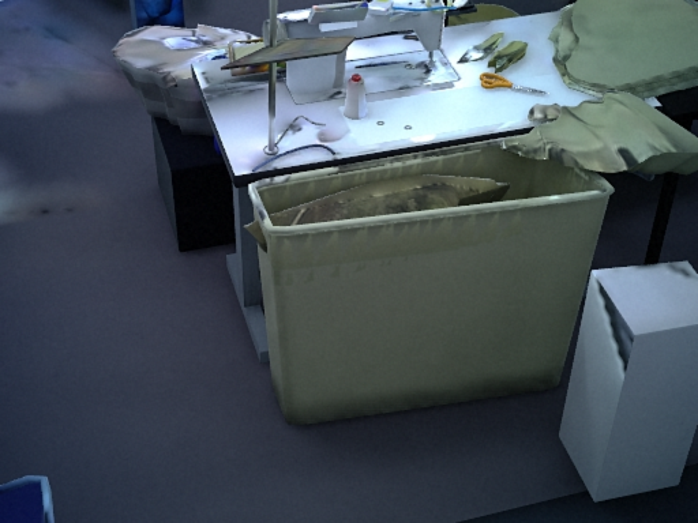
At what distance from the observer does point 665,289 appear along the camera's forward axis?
2.90 metres

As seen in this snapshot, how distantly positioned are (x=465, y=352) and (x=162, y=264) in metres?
1.11

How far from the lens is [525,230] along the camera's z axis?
3055 mm

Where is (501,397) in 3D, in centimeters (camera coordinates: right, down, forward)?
(43.9, 39.2, 346.9)

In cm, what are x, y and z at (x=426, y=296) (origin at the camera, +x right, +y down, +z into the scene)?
(20.1, 9.1, 313.7)

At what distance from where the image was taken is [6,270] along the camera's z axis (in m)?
3.85

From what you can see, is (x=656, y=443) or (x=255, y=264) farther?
(x=255, y=264)

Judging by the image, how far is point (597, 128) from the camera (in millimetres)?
3101

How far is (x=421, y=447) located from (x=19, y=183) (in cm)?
179.7

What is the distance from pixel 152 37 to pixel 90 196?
0.64 meters

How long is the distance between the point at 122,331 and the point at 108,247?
1.344 feet

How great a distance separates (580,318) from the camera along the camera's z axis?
3.73 metres

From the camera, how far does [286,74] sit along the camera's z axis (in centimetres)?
331.8

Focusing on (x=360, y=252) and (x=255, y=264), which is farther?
(x=255, y=264)

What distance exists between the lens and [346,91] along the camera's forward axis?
125.87 inches

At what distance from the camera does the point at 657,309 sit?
284.8 centimetres

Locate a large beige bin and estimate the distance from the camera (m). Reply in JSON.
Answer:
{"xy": [427, 243], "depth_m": 3.014}

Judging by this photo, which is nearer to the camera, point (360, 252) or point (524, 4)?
point (360, 252)
